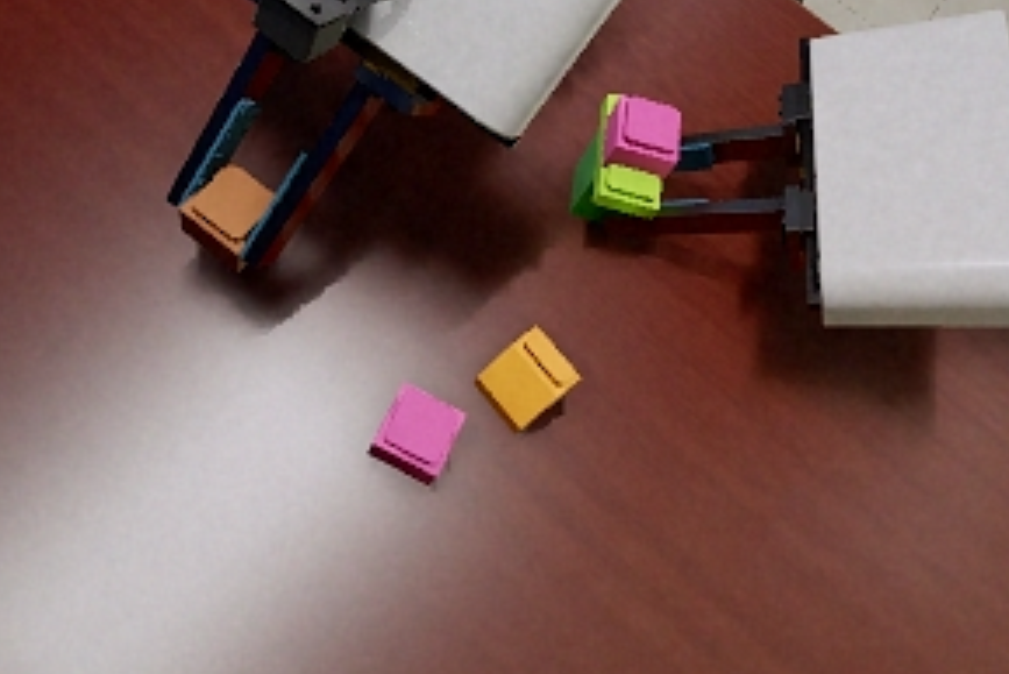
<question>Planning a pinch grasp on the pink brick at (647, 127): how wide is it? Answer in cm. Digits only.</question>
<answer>3.6</answer>
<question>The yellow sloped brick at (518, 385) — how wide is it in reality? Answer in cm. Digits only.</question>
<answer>4.2</answer>
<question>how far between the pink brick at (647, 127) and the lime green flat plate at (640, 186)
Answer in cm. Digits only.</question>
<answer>2.9</answer>
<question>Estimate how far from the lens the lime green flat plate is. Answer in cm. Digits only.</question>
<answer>43.0</answer>
